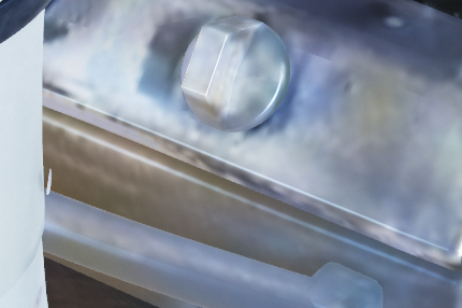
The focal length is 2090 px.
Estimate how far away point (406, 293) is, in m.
0.895
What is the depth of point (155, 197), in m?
0.948
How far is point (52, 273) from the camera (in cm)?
101.5
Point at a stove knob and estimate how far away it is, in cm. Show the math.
Location: (218, 67)
Opposite edges: (216, 129), (253, 19)
Apparent size = √((253 − 216)² + (129 − 19)²) = 116 px
Actual size ≈ 4.9 cm
Depth = focal length × actual size / apparent size = 2090 × 4.9 / 116 = 88.3 cm
